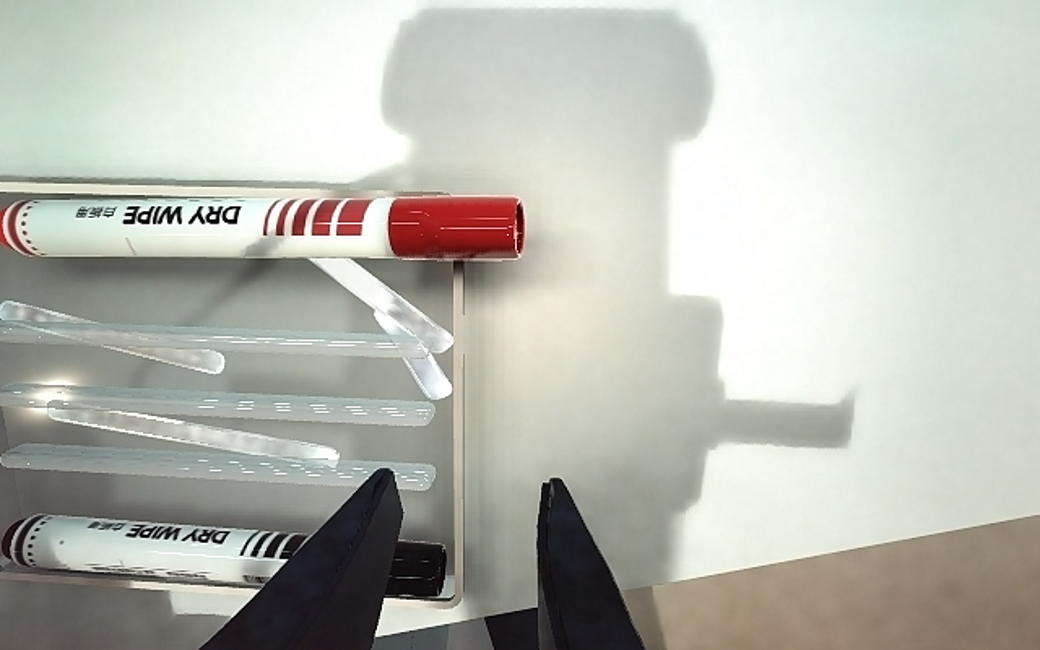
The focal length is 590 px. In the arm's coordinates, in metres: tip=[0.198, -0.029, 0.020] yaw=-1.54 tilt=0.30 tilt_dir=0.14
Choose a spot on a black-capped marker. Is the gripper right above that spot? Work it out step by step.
Black-capped marker: at (57, 548)
Where the gripper would land: (505, 384)
Offset right in the picture: about -0.132 m
Offset up in the picture: about -0.053 m
Picture right, in the arm's axes = (cos(yaw), sin(yaw)) = (cos(-1.54), sin(-1.54)) = (0.031, -1.000)
Picture up, in the arm's axes = (-sin(yaw), cos(yaw)) = (1.000, 0.031)
Move = offset right * picture right + offset up * picture up = -0.132 * (0.031, -1.000) + (-0.053) * (1.000, 0.031) = (-0.057, 0.130) m
Goal = tip + move = (0.198, -0.029) + (-0.057, 0.130) = (0.141, 0.101) m
Length of the move = sqrt((-0.057)^2 + 0.130^2) = 0.142 m
Lined up (within 0.02 m)? 0.142 >= 0.02, so no
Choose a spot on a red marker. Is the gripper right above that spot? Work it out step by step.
Red marker: at (459, 225)
Where the gripper would land: (505, 384)
Offset right in the picture: about -0.010 m
Offset up in the picture: about 0.048 m
Picture right, in the arm's axes = (cos(yaw), sin(yaw)) = (cos(-1.54), sin(-1.54)) = (0.031, -1.000)
Picture up, in the arm's axes = (-sin(yaw), cos(yaw)) = (1.000, 0.031)
Move = offset right * picture right + offset up * picture up = -0.010 * (0.031, -1.000) + 0.048 * (1.000, 0.031) = (0.048, 0.011) m
Goal = tip + move = (0.198, -0.029) + (0.048, 0.011) = (0.246, -0.018) m
Length of the move = sqrt(0.048^2 + 0.011^2) = 0.049 m
Lined up (within 0.02 m)? 0.049 >= 0.02, so no
